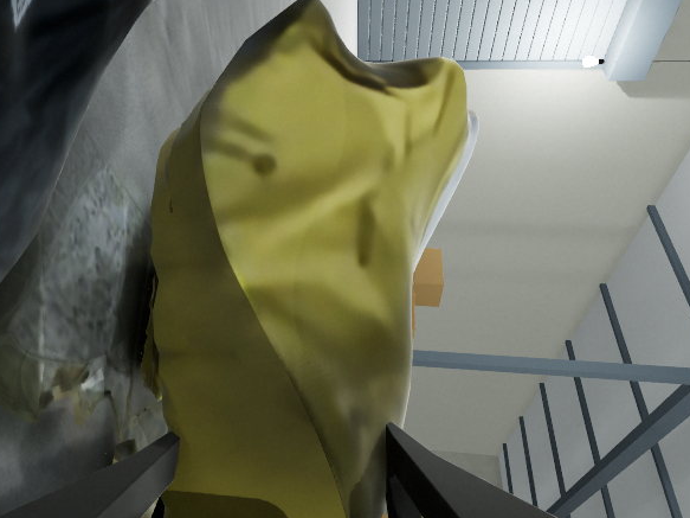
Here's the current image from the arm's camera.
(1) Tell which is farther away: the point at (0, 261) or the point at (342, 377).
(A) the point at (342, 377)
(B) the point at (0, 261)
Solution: (B)
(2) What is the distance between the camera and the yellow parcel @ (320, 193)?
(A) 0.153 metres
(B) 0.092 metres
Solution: (A)
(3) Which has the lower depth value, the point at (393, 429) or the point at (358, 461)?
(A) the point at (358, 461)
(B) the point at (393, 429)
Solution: (A)
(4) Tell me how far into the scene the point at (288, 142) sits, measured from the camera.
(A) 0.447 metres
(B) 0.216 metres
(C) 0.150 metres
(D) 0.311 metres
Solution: (C)
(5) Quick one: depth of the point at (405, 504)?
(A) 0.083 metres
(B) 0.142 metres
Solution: (B)
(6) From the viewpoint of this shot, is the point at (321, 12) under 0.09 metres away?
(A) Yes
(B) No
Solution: (B)
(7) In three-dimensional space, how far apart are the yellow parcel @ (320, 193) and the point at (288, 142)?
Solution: 0.018 metres
